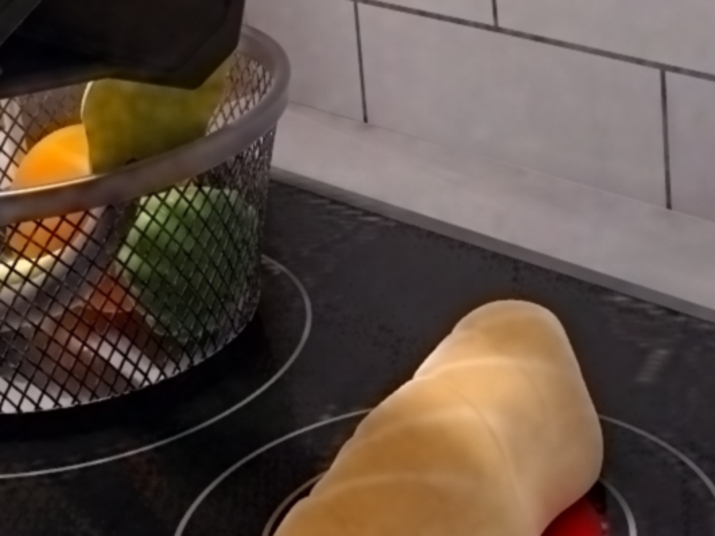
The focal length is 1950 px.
Is the spot at pixel (38, 280) more than 10 in from where the picture was taken? Write 1 for yes and 0 for no.

1

What's the distance from my viewpoint to the spot at pixel (4, 496)? Roughly is fine.

About 14 in.

I'd like the distance from the camera to the spot at pixel (185, 319). Roughly is fine.

About 14 in.

Looking at this photo, what's the depth of the spot at pixel (210, 179)? Roughly is fine.

About 19 in.

Which is nearest the camera out of the spot at pixel (37, 388) and the spot at pixel (614, 525)?

The spot at pixel (614, 525).

Calculate the distance from the spot at pixel (210, 179) to the spot at pixel (4, 496). Roughly is fine.

About 6 in.

